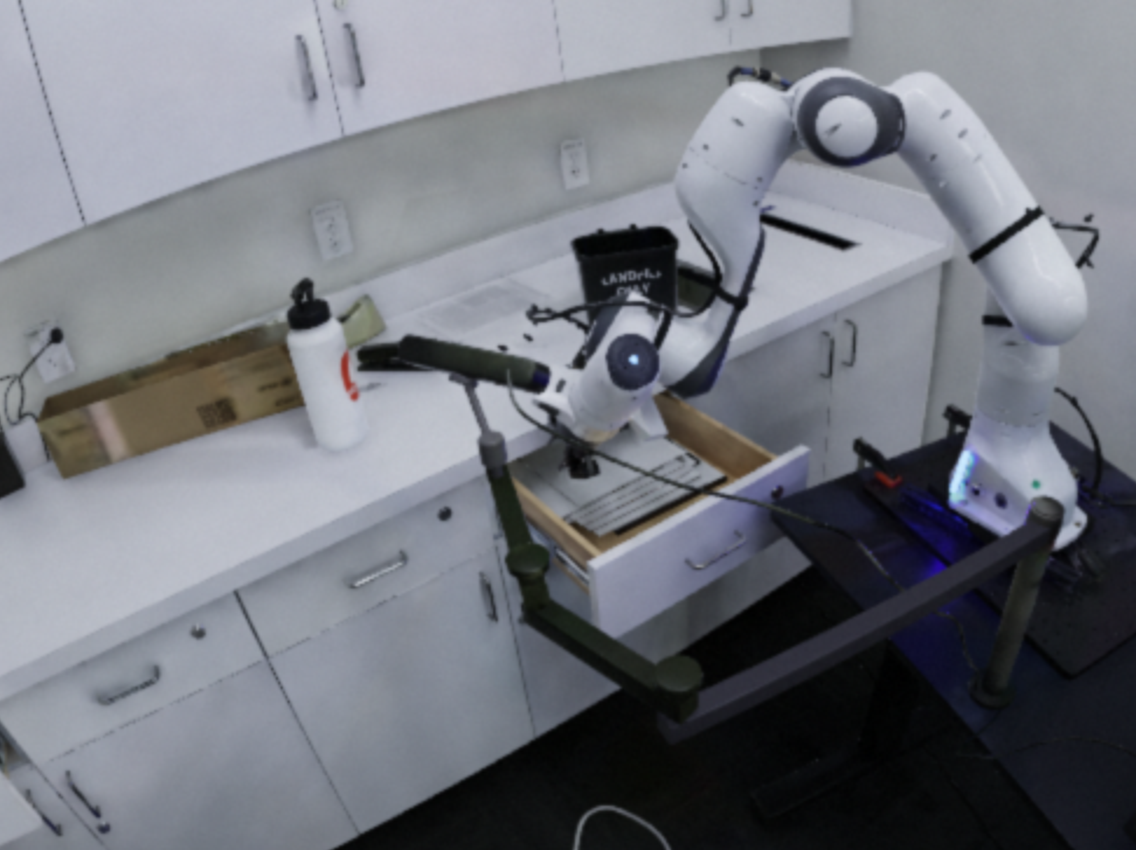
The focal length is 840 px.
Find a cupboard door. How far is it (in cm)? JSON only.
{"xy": [396, 669], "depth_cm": 142.0}
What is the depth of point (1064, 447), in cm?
120.8
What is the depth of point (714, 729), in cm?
179.6
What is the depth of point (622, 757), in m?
1.77
